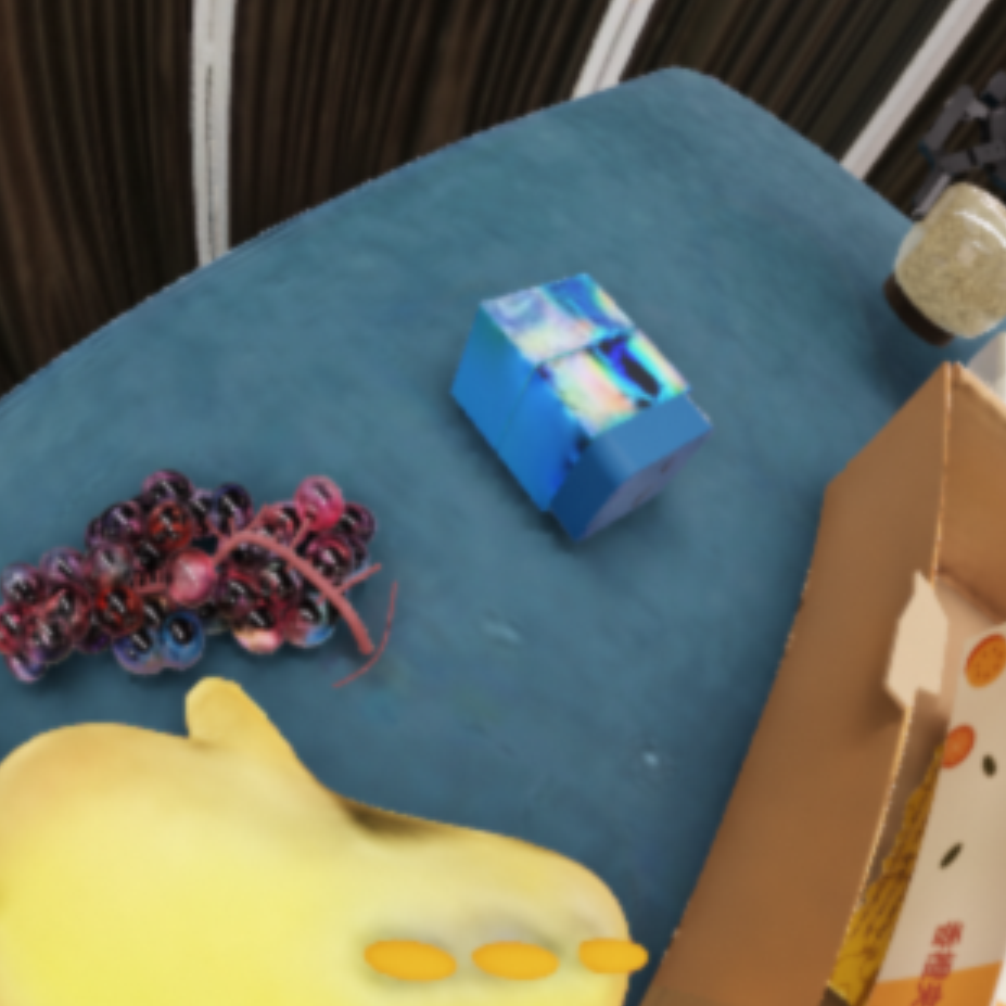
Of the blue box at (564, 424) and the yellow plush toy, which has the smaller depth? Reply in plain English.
The closer one is the yellow plush toy.
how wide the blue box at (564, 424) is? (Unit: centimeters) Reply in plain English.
I'd estimate 11.1 centimeters.
